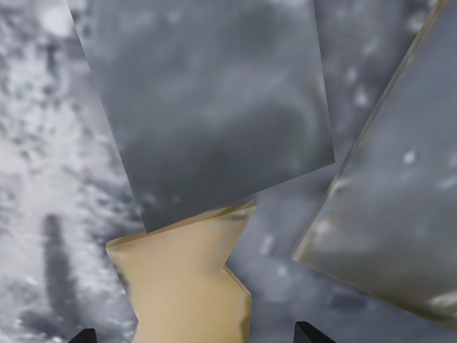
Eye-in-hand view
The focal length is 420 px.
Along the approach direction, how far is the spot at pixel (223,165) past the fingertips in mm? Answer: 7
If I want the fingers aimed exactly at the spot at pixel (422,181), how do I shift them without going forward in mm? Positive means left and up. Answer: (-55, 44)
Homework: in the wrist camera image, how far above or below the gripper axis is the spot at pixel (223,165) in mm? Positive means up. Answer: 48
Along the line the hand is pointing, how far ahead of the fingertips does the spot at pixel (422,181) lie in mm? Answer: 7
